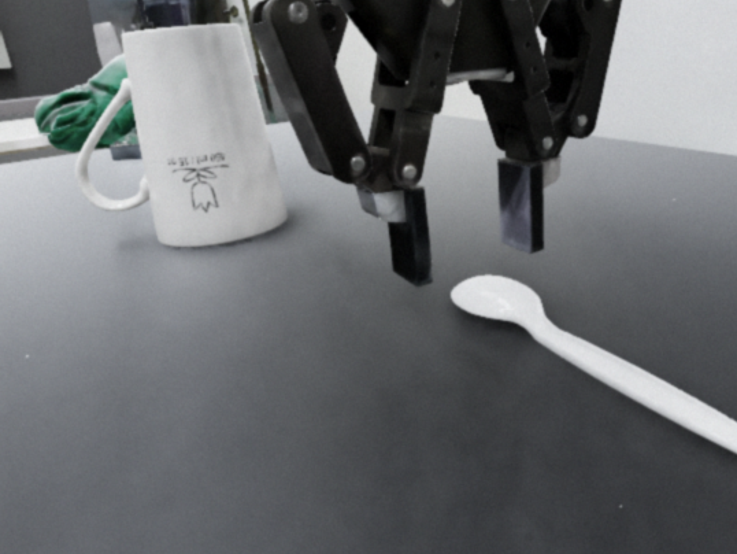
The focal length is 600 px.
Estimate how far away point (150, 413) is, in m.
0.202
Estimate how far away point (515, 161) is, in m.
0.243
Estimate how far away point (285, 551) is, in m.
0.141
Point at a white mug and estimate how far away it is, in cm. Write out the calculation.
Location: (177, 132)
Edges: (140, 30), (194, 246)
Span in pixels = √((194 − 140)² + (246 − 30)²) = 223 px
Real span ≈ 12.7 cm
Depth = focal length × real span ÷ span in pixels = 600 × 12.7 ÷ 223 = 34.2 cm
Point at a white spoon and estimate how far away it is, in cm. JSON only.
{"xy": [632, 383], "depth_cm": 19.1}
